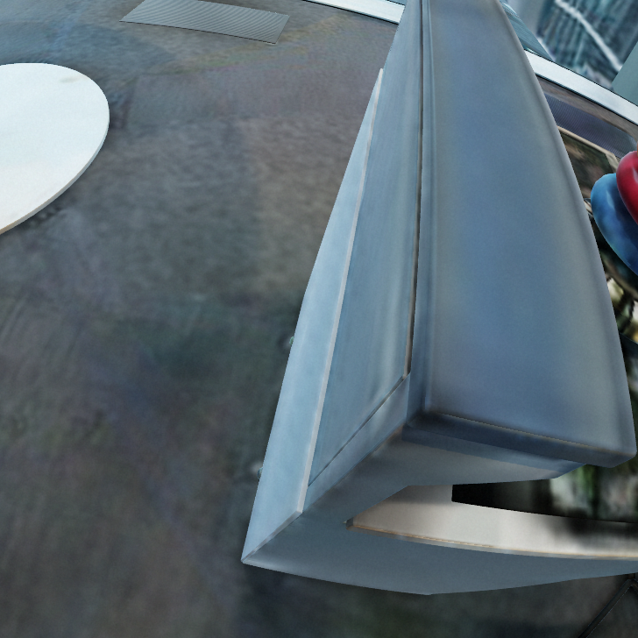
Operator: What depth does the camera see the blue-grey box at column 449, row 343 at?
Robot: 3.3 inches
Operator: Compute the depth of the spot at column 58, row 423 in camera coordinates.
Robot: 19.5 inches
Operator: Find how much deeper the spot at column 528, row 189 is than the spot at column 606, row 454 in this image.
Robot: 1.5 inches
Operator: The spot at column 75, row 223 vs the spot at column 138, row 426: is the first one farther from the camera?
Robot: yes
